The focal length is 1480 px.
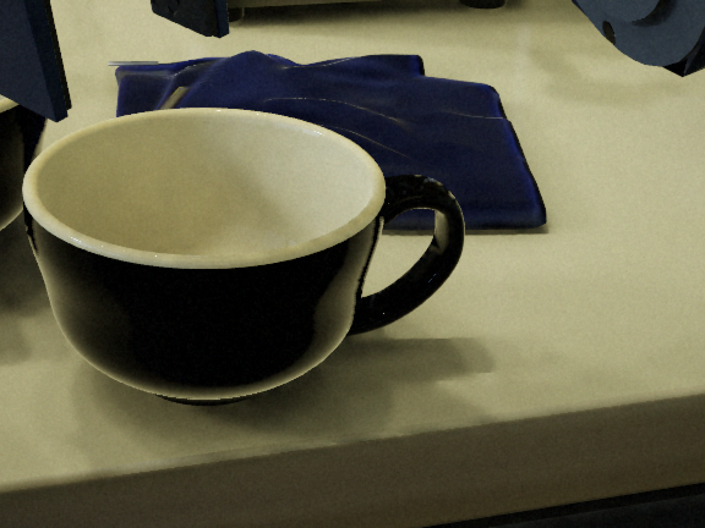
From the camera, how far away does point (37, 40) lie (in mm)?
358

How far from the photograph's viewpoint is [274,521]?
1.436ft

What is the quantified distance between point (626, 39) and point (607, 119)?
0.437 metres

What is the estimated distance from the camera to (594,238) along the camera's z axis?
55.0cm

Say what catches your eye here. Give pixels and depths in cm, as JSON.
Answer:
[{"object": "black cup", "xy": [163, 260], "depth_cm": 38.6}]

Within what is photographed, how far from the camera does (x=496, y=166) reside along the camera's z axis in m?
0.575

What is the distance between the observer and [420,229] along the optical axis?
0.547 metres

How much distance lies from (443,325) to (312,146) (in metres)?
0.076

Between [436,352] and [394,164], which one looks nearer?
[436,352]

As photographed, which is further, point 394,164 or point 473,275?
point 394,164

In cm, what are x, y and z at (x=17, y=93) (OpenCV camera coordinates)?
(-8.5, -4.4, 37.9)

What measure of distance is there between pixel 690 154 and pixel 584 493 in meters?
0.206

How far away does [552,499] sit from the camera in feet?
1.528

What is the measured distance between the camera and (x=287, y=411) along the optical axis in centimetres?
44.3

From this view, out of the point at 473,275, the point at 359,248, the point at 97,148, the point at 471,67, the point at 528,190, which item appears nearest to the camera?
the point at 359,248

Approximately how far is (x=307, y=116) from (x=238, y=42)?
0.122 metres

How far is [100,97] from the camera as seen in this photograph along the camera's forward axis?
2.125 ft

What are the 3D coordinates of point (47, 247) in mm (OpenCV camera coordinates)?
(-83, -5, 405)
